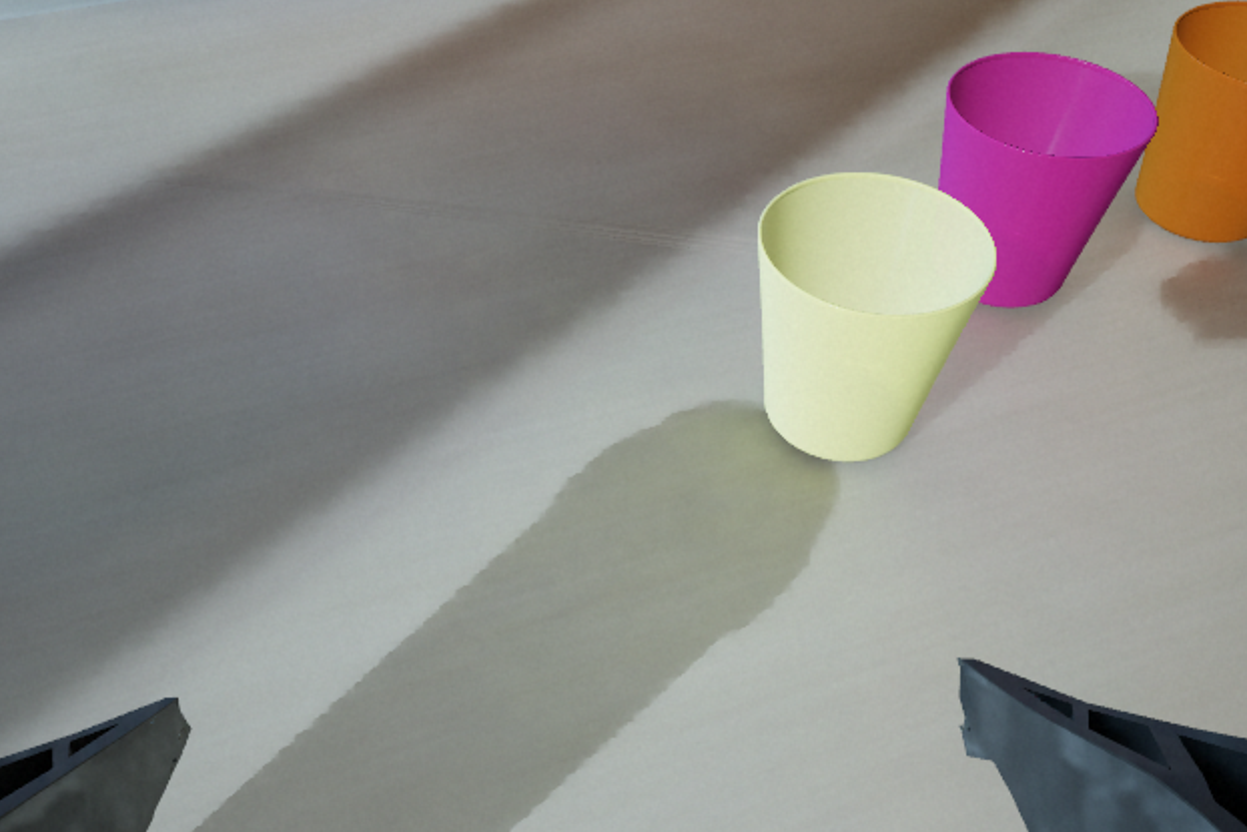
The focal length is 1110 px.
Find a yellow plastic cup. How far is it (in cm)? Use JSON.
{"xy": [897, 267], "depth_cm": 40.4}
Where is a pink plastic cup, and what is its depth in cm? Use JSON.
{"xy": [1051, 151], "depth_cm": 46.4}
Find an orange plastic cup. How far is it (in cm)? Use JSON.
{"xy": [1227, 163], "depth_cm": 45.4}
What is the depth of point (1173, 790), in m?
0.078
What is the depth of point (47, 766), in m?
0.100
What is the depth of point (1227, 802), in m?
0.088
